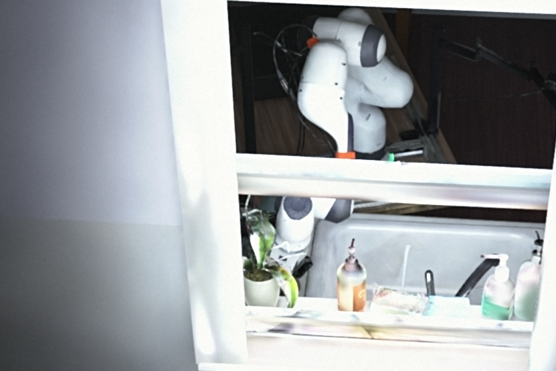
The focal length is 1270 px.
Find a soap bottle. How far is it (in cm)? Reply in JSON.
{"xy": [346, 282], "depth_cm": 267.6}
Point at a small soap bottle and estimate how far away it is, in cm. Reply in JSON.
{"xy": [502, 305], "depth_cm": 270.8}
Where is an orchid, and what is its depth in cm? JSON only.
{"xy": [267, 275], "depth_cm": 270.6}
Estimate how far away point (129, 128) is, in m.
2.337
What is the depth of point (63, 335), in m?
2.688
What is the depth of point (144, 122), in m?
2.327
